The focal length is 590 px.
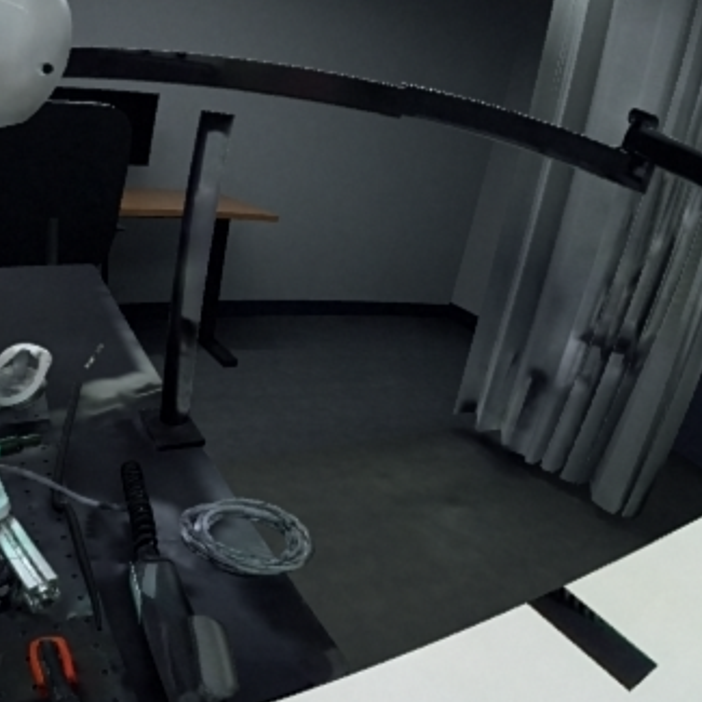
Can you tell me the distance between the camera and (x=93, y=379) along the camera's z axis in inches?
30.23

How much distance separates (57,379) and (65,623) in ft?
1.50

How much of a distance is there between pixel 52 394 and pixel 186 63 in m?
0.47

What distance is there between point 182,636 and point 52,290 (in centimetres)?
94.2

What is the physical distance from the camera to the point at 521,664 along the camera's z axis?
1.183 ft

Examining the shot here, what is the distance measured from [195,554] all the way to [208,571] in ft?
0.07

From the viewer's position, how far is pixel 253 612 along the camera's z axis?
0.44 meters

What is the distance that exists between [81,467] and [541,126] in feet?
1.79

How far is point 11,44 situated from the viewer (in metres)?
0.24

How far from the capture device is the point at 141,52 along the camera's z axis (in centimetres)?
42.8

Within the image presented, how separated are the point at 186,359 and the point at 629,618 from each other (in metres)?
0.52

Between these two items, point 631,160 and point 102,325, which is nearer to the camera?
point 631,160

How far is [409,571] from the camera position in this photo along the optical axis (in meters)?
1.59

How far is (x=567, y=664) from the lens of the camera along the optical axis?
366 millimetres

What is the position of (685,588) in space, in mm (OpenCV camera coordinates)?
(332, 221, 481)

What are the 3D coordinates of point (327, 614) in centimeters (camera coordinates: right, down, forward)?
(-6.3, 65.3, 136.7)

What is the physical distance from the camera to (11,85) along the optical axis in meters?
0.26

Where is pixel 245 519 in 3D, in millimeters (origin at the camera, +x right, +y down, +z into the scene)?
(-104, 162, 552)

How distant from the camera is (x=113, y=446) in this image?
2.048ft
